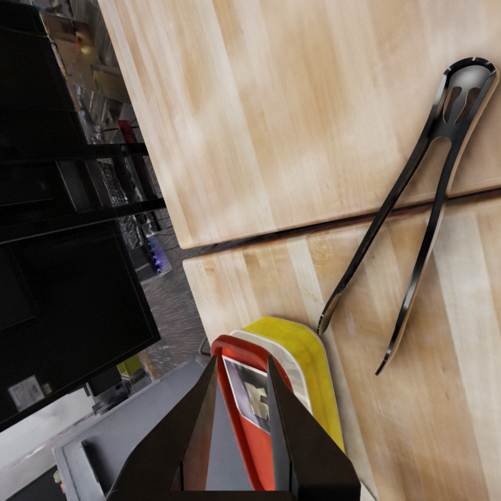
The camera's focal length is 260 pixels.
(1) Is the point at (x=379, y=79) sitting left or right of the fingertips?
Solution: Right.
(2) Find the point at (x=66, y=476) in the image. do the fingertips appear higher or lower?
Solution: The fingertips are higher in the image.
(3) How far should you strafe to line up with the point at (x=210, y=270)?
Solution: Just about 5.8 cm left.
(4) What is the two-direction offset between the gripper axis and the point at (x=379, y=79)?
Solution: Shift 9.4 cm right and 18.4 cm up.
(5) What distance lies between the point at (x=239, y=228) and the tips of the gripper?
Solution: Looks like 19.6 cm.
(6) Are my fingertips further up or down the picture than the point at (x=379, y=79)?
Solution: The fingertips are further down in the picture.
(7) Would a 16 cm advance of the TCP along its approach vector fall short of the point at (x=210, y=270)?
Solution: Yes
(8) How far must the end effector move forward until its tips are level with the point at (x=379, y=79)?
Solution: Roughly 4.4 cm ahead of the tips.
